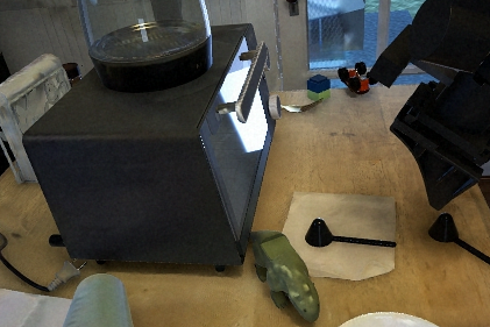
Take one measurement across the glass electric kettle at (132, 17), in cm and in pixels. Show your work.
Physical size ≈ 14.6 cm
Edges: (81, 25), (205, 7)
Apparent size = √((205 - 81)² + (25 - 7)²) = 125 px
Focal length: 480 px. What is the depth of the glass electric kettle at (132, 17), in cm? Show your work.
Depth = focal length · physical size / apparent size = 480 · 14.6 / 125 = 56.1 cm
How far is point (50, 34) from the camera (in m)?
2.087
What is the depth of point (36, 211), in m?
0.766
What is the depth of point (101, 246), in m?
0.600
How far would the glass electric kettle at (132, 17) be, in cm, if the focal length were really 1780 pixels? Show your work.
Depth = focal length · physical size / apparent size = 1780 · 14.6 / 125 = 207.9 cm
